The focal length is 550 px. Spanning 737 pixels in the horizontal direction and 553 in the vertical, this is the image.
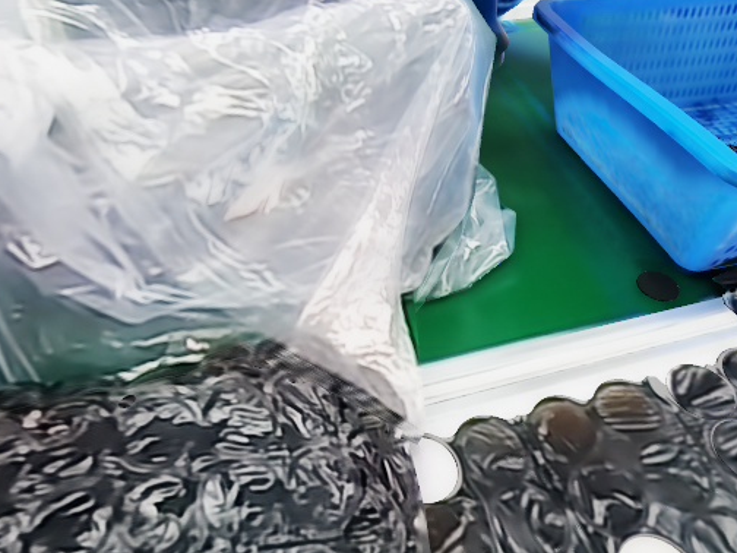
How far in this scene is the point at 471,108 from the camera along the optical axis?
1.084 ft

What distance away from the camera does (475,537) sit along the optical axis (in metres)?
0.276

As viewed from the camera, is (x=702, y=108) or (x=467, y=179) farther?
(x=702, y=108)

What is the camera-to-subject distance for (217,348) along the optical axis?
31.0 centimetres

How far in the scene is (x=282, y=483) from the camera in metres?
0.275

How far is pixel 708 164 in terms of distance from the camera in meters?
0.332

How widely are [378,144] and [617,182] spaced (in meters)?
0.282

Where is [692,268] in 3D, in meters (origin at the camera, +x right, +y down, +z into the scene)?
(0.240, -0.006, 0.417)

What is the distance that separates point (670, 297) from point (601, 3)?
0.287 meters

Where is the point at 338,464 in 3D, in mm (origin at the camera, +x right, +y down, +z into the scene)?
(-16, 96, 281)

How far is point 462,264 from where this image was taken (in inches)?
16.12

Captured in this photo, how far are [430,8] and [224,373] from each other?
0.713 ft

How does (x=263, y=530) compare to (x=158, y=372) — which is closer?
(x=263, y=530)

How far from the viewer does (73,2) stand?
21.6 centimetres

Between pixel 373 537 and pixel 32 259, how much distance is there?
0.689 ft

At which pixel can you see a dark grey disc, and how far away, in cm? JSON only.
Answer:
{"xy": [695, 394], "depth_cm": 33.9}

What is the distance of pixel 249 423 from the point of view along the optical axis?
0.955ft

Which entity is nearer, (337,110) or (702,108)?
(337,110)
